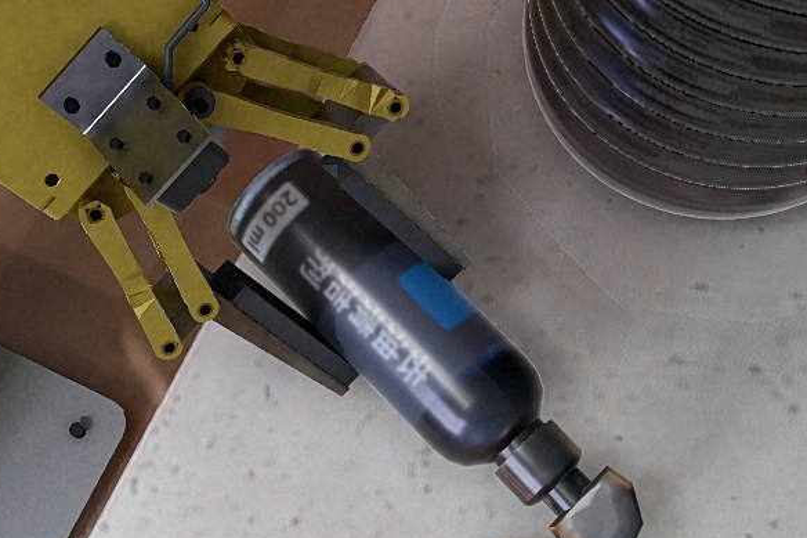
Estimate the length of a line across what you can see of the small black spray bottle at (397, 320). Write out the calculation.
Real size ≈ 14.0 cm
Endpoints: (255, 178), (520, 444)
Size in pixels = √((520 − 255)² + (444 − 178)²) = 375 px
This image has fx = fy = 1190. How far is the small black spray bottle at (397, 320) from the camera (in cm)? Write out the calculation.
Depth = focal length × real size ÷ size in pixels = 1190 × 14.0 ÷ 375 = 44.4 cm
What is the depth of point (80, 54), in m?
0.34
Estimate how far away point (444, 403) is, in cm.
42.4
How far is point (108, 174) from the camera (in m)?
0.37
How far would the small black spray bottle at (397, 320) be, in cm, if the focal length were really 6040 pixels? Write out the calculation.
Depth = focal length × real size ÷ size in pixels = 6040 × 14.0 ÷ 375 = 225.5 cm
